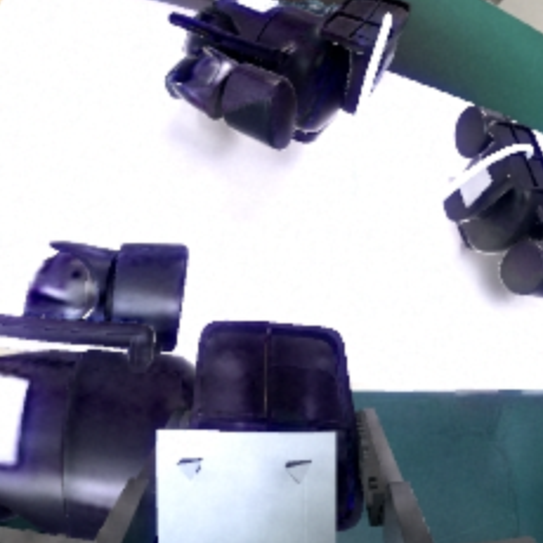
In terms of distance to the camera, which is greater: point (223, 225) or point (289, 539)?
point (223, 225)
How far does point (175, 501) sit from point (211, 317) in centimetres? Leave out the unit.
34.7
What's the straight distance from point (223, 225) over to point (301, 530) in centimetres? Leave out the unit.
40.0
What distance separates point (211, 317) from the camera in centimetres? Leave out the unit.
42.3
closer to camera: point (345, 38) or point (468, 253)?
point (345, 38)
Quick one: depth of point (175, 501) in centimetres? Leave out the unit.
7.8
Not the pixel distance, the real one: how far is point (289, 539) from point (345, 38) in centimetres? Leave out the unit.
38.3
